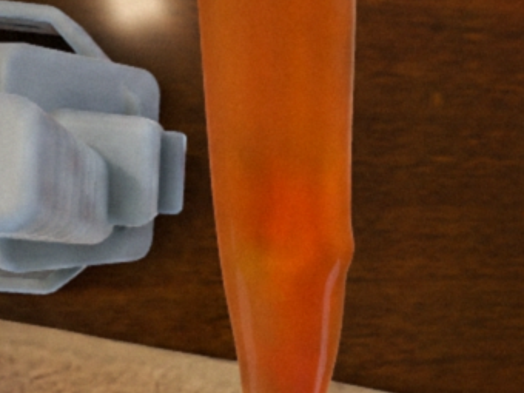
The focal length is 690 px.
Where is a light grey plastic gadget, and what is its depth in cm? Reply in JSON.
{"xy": [40, 170], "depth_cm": 13.4}
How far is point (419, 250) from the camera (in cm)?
26.8
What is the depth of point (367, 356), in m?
0.273
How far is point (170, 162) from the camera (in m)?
0.217
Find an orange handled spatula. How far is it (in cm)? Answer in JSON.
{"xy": [304, 70], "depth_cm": 8.1}
